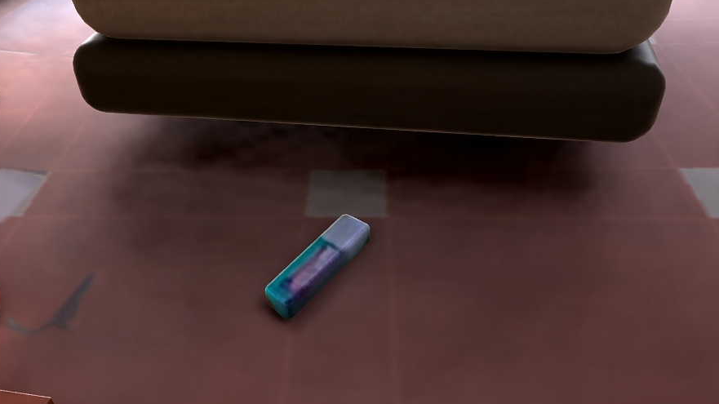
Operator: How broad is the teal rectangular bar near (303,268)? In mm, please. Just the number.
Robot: 29
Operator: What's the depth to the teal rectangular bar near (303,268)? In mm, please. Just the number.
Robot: 455
